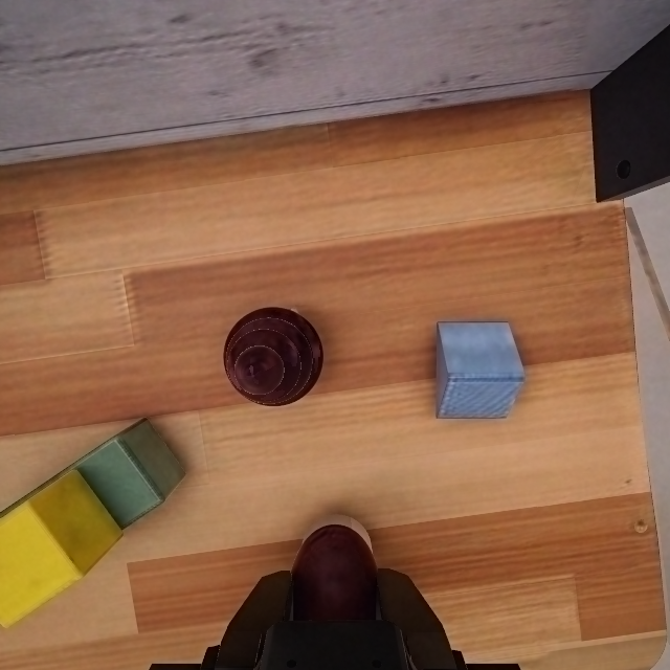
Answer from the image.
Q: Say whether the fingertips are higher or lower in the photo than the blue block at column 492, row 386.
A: Lower.
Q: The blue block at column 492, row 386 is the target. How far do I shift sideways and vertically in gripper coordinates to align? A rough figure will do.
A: 6 cm to the right; 7 cm up.
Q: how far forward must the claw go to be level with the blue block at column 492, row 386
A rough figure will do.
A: 2 cm.
